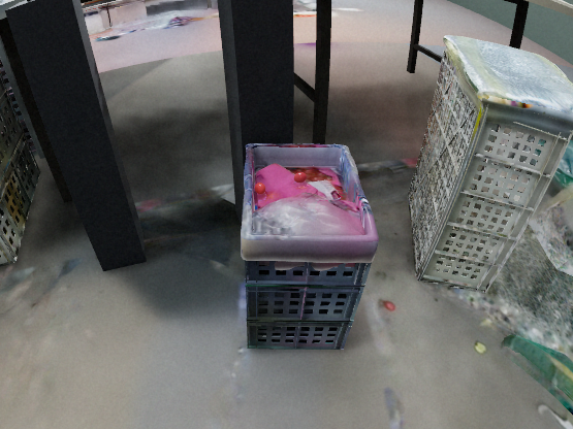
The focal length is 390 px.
The distance between the lens and the spot at (569, 102) is 719mm.
The actual distance between the spot at (182, 170) and the spot at (25, 297) is close to 767mm.
From the viewpoint of this photo, the spot at (181, 284) is 1076mm away.
Given the spot at (177, 71) and the spot at (25, 297), the farther one from the lens is the spot at (177, 71).
Depth-wise, of the spot at (443, 423) and the spot at (182, 170), the nearer is the spot at (443, 423).
Measured from the camera, the spot at (259, 402) is 825mm away.
The distance from the spot at (181, 284) to the spot at (443, 423) is 806mm.
In the real scene, the spot at (259, 402) and the spot at (177, 71) are separated by 2152mm, point to point.
